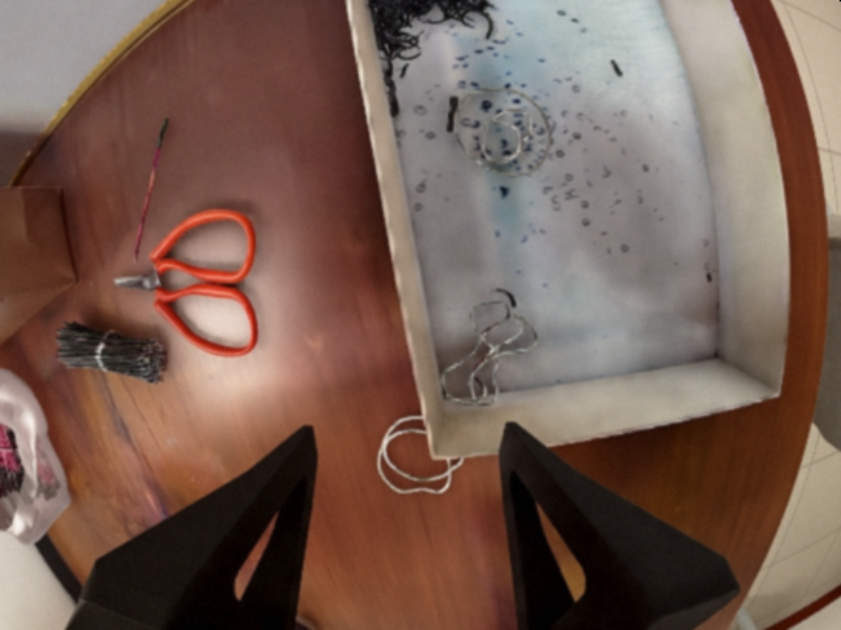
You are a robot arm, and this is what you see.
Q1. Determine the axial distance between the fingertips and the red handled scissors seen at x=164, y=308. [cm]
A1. 8.8 cm

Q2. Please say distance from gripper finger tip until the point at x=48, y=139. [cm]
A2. 35.0 cm

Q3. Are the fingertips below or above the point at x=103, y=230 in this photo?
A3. below

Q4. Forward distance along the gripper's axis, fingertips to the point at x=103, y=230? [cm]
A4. 11.7 cm

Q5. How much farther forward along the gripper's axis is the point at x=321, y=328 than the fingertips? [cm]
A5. 8.3 cm

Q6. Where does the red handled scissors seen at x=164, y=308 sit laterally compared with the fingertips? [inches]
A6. left by 5.5 in

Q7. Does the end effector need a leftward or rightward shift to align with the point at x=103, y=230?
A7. left

